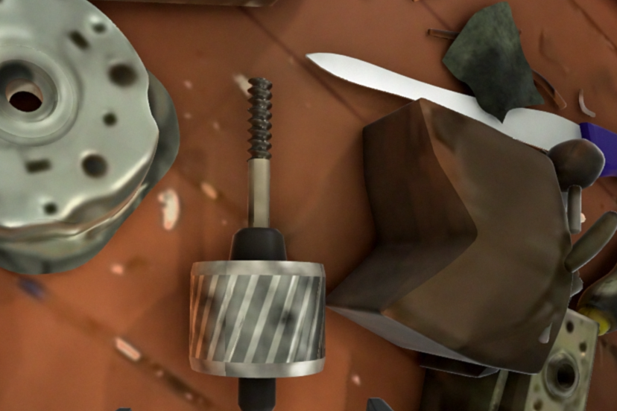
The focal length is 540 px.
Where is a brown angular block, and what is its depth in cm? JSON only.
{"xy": [479, 304], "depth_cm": 15.6}
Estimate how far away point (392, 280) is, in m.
0.173
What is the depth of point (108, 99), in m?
0.153
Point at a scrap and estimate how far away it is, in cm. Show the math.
Position in the image: (547, 86)
Edge pixels: (531, 70), (564, 107)
Apparent size = √((564 - 531)² + (107 - 70)²) = 50 px
Real size ≈ 2.4 cm
Depth = focal length · real size / apparent size = 540 · 2.4 / 50 = 25.9 cm
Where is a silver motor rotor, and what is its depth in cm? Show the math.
Position in the image: (234, 301)
Edge pixels: (190, 306), (325, 306)
Apparent size = 325 - 190 = 135 px
Real size ≈ 4.0 cm
Depth = focal length · real size / apparent size = 540 · 4.0 / 135 = 16.0 cm
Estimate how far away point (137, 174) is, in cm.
15.5
